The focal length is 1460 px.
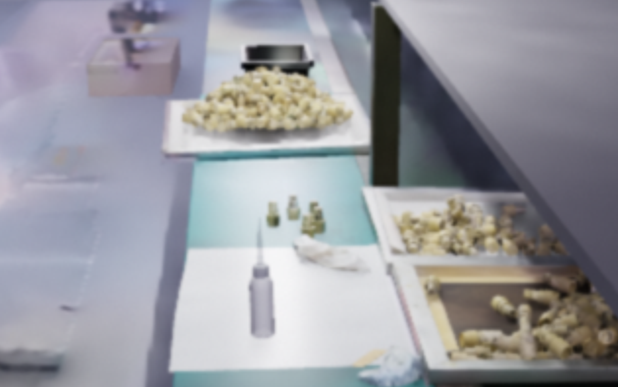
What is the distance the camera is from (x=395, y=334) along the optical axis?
1864 mm

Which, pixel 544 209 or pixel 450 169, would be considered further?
pixel 450 169

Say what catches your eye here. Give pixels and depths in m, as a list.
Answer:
- white cloth (338, 254): 2.152 m

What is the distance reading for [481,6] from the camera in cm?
232.2

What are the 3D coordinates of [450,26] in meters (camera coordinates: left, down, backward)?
(-0.203, -0.240, -2.101)

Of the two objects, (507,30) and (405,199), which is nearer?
(507,30)

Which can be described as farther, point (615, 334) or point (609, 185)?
point (615, 334)

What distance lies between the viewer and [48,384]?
362.5cm

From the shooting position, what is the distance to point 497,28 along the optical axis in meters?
2.09

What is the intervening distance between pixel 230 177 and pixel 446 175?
410mm

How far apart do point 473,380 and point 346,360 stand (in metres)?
0.17

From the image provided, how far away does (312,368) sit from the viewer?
1762 mm

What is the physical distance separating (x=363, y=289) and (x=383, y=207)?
33.1 cm

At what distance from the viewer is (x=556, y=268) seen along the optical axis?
207.2 centimetres

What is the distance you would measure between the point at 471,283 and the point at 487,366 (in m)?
0.36

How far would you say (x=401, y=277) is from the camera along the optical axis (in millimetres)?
2008

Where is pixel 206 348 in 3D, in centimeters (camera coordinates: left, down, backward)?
(12.8, 19.5, -183.5)

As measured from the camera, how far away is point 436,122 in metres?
3.22
